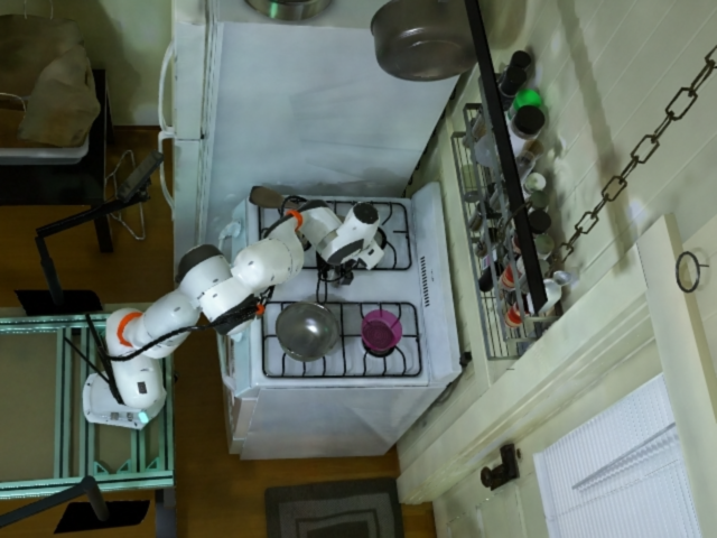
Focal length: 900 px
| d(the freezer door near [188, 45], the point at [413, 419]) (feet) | 5 |
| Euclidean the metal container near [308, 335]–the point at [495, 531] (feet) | 3 |
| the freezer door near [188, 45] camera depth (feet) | 7 |
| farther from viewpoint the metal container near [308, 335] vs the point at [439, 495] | point at [439, 495] |
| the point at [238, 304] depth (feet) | 7 |
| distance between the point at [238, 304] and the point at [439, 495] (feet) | 5 |
